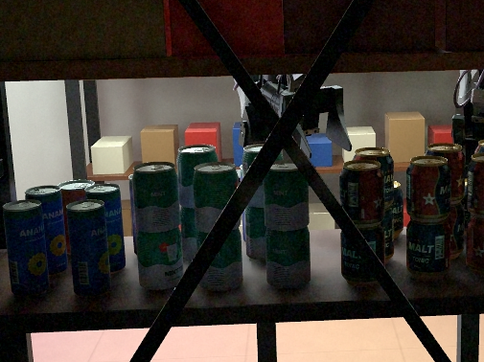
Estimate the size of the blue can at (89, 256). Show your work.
True span ≈ 13.9 cm
Edge pixels: (84, 200), (93, 297)
Span in pixels = √((93 − 84)² + (297 − 200)²) = 97 px
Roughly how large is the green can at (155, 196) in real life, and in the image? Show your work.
True span ≈ 10.7 cm
Edge pixels: (153, 161), (158, 231)
Span in pixels = √((158 − 153)² + (231 − 161)²) = 70 px
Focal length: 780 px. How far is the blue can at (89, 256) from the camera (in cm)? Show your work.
Distance from the camera = focal length × true span ÷ span in pixels = 780 × 13.9 ÷ 97 = 111.8 cm
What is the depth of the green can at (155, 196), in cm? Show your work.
Distance from the camera = focal length × true span ÷ span in pixels = 780 × 10.7 ÷ 70 = 119.2 cm
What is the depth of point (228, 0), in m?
1.021
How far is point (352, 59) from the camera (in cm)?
102.3
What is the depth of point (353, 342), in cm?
314.0
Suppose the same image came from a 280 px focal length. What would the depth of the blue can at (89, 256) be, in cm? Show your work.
Distance from the camera = focal length × true span ÷ span in pixels = 280 × 13.9 ÷ 97 = 40.1 cm
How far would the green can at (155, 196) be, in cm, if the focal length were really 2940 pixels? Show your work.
Distance from the camera = focal length × true span ÷ span in pixels = 2940 × 10.7 ÷ 70 = 449.4 cm
